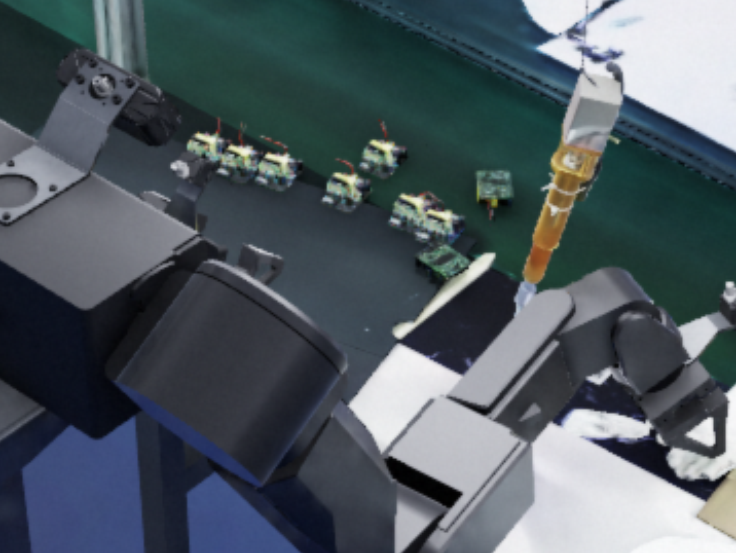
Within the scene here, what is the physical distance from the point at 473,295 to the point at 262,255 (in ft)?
0.777

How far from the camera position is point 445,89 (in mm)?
2643

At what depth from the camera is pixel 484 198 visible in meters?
2.457

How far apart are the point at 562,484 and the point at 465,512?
0.275 m

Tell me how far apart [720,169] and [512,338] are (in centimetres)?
58.5

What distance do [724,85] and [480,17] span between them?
0.975 ft

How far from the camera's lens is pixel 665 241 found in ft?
7.999

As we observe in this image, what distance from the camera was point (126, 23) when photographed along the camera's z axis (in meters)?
2.559

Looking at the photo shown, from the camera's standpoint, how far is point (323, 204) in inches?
97.07

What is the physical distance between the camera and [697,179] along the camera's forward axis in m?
2.520

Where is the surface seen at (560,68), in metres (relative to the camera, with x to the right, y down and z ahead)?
(0.213, -0.231, 2.673)

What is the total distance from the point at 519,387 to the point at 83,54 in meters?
0.488

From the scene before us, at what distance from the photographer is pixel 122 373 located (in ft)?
5.257

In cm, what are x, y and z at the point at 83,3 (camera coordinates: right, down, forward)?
(-32.3, -31.1, 276.7)

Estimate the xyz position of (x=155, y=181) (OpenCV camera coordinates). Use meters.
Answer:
(-0.218, -0.097, 2.495)

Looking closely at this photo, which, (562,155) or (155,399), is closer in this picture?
(155,399)

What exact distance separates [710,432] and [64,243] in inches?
30.61

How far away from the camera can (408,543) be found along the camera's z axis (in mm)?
1871

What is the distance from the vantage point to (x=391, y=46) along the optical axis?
270.7 centimetres
